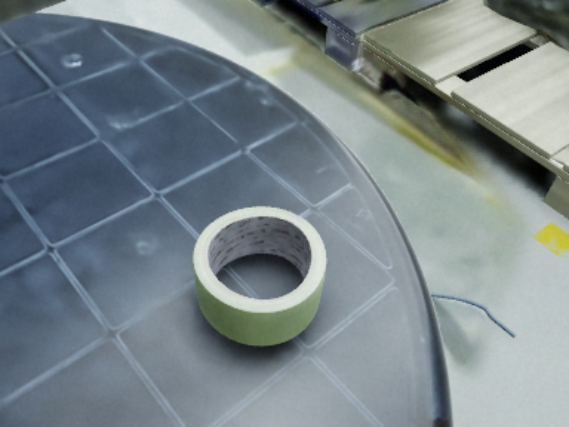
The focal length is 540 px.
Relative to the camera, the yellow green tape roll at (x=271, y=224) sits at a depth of 42.9 centimeters.
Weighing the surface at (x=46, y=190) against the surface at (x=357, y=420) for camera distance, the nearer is the surface at (x=357, y=420).
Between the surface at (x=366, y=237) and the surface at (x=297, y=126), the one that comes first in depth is the surface at (x=366, y=237).
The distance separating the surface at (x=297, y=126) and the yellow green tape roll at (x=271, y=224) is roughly 18.0 centimeters.
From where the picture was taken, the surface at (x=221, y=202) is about 49.6 centimeters away.
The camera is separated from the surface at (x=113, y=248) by 45.4 centimeters.
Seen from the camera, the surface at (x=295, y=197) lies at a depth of 50.5 centimeters.
